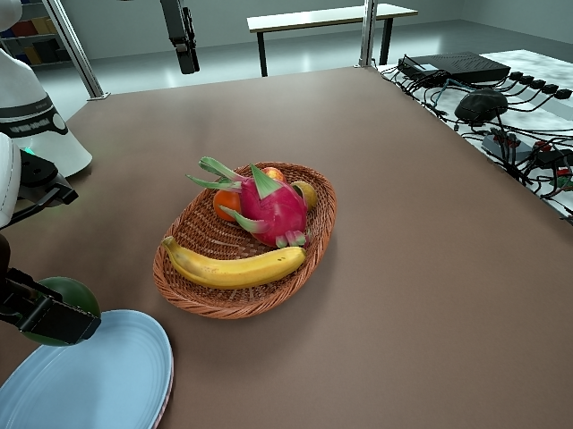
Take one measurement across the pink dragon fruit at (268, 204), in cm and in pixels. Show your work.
Actual size ≈ 20.2 cm
Edges: (210, 157), (310, 239)
Size in the image = √((310 − 210)² + (239 − 157)²) = 129 px
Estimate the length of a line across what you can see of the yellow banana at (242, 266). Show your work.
Actual size ≈ 16.8 cm
Edges: (171, 260), (293, 271)
Size in the image = √((293 − 171)² + (271 − 260)²) = 122 px
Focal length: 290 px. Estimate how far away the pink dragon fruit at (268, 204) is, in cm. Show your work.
Distance from the camera = focal length × actual size / size in the image = 290 × 20.2 / 129 = 45.4 cm
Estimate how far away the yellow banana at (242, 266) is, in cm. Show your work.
Distance from the camera = focal length × actual size / size in the image = 290 × 16.8 / 122 = 39.9 cm
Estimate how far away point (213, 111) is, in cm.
100.8
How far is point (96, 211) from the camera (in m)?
0.617
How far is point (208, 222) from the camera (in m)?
0.517
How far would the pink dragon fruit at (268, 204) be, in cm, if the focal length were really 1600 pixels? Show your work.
Distance from the camera = focal length × actual size / size in the image = 1600 × 20.2 / 129 = 250.5 cm
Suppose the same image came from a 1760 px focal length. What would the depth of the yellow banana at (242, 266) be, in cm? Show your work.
Distance from the camera = focal length × actual size / size in the image = 1760 × 16.8 / 122 = 242.4 cm
